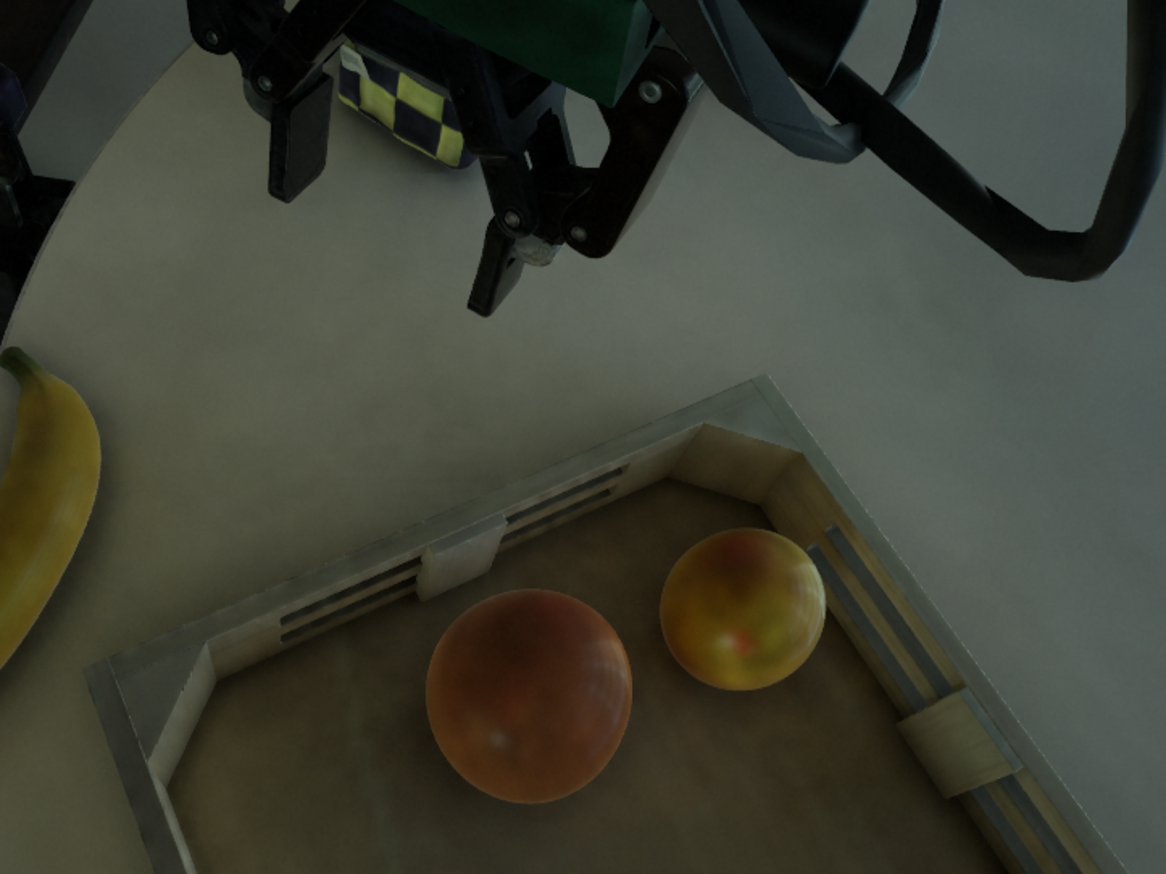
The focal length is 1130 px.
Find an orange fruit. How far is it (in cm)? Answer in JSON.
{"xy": [560, 697], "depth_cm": 35.6}
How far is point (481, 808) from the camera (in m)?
0.406
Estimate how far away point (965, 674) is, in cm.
40.0
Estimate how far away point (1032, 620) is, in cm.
47.5
